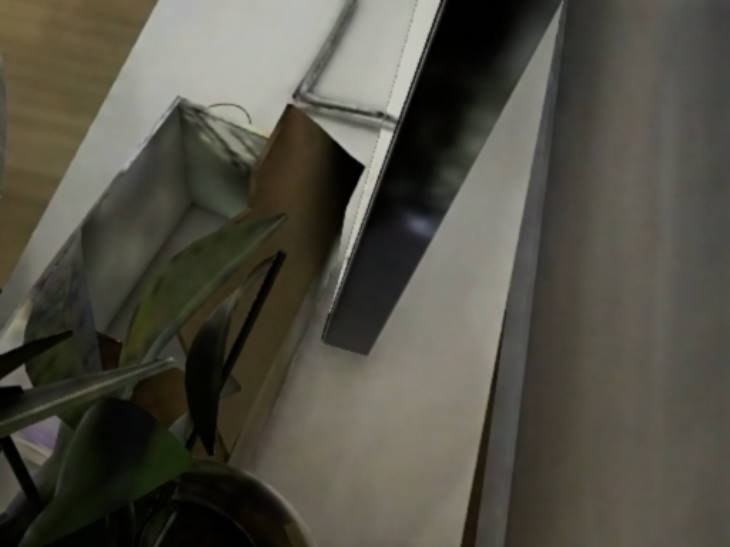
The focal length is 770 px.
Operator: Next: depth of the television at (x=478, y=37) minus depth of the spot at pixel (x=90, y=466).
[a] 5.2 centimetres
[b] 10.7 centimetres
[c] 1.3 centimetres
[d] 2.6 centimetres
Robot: b
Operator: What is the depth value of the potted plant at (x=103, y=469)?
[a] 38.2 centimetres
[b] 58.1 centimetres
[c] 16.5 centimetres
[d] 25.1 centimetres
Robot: c
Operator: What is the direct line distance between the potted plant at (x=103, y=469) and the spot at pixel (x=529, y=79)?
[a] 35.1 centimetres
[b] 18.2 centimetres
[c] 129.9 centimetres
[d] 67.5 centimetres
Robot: d
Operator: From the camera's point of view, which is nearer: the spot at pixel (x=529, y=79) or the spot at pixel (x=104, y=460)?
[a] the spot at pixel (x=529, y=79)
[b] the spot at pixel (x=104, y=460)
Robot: b
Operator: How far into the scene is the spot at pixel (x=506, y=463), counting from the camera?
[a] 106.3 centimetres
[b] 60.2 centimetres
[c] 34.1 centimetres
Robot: a
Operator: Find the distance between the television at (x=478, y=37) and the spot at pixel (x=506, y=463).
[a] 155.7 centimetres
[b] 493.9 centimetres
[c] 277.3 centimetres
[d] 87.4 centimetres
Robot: d
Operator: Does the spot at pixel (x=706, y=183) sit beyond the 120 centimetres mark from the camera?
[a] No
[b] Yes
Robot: a
